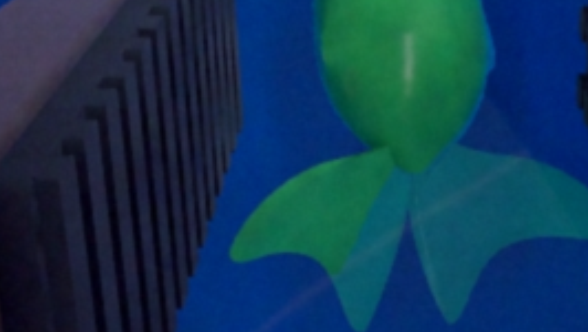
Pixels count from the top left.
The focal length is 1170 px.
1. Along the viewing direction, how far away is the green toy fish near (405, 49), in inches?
about 3.9in
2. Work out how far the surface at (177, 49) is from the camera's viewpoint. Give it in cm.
about 7.5cm
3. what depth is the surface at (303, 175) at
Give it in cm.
about 9.7cm
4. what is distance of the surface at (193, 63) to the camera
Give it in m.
about 0.080m
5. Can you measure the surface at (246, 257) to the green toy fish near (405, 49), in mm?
about 22mm
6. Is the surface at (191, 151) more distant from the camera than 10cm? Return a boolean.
false
